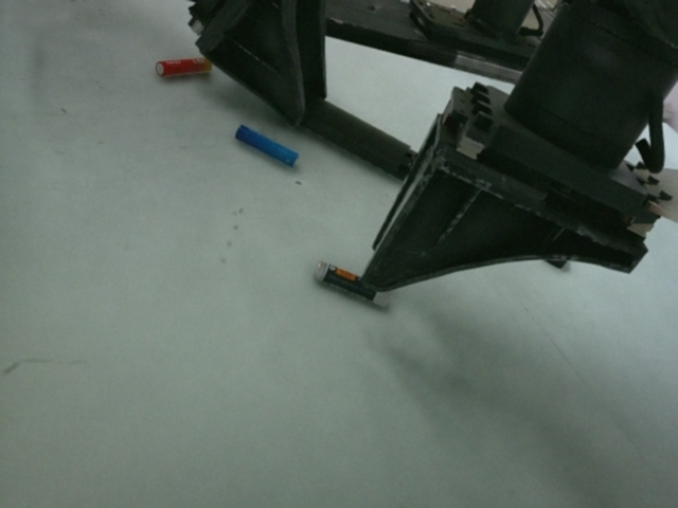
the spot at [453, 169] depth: 26.7 centimetres
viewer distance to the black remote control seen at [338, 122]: 46.6 centimetres
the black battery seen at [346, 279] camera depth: 34.7 centimetres
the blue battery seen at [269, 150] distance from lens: 42.0 centimetres
